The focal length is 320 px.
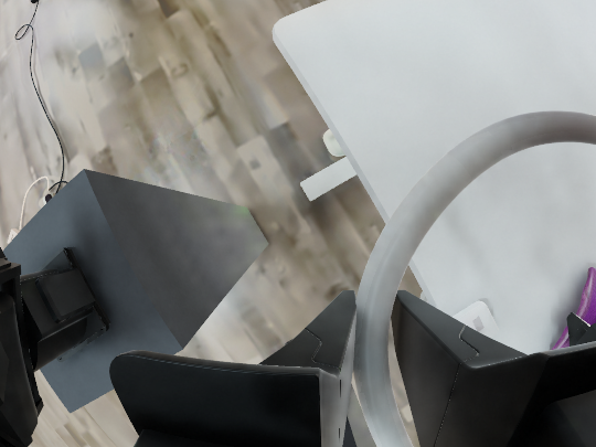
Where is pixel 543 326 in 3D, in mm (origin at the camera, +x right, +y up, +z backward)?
(297, -126, -300)

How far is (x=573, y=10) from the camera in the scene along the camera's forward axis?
11.61 inches

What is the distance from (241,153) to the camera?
1059 mm

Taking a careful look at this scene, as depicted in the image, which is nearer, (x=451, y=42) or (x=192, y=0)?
(x=451, y=42)

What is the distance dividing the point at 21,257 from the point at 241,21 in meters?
1.169

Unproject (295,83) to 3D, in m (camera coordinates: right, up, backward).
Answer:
(-0.018, 0.489, -1.062)

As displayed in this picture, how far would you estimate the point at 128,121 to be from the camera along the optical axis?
104.9cm

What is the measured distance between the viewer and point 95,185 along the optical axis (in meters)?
0.197

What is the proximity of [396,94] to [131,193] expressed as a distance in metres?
0.262

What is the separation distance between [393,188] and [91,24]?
59.43 inches

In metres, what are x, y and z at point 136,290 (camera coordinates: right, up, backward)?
(-0.107, -0.043, -0.192)

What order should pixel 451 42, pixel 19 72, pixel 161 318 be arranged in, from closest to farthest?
1. pixel 161 318
2. pixel 451 42
3. pixel 19 72

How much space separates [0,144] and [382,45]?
166.9 cm

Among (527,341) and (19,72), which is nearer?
(527,341)

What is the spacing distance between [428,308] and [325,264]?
3.275 ft

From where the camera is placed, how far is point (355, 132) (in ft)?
0.956

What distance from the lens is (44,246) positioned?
0.190m

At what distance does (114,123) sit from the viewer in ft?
3.437

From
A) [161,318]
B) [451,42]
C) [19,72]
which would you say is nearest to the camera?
[161,318]

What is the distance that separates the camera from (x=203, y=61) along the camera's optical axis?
1.053 m

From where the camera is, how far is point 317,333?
0.224 ft

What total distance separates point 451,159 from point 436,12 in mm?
330
